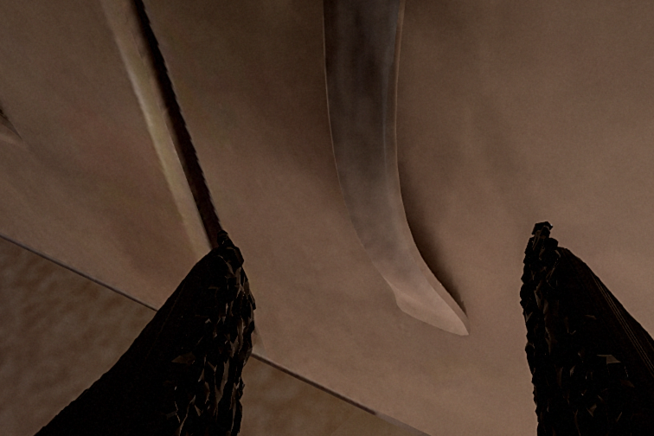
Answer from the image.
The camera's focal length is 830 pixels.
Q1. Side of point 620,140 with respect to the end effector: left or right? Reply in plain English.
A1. In this image, point 620,140 sits on the gripper's right.

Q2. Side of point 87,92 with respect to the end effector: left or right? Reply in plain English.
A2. Relative to my fingers, point 87,92 is on my left.

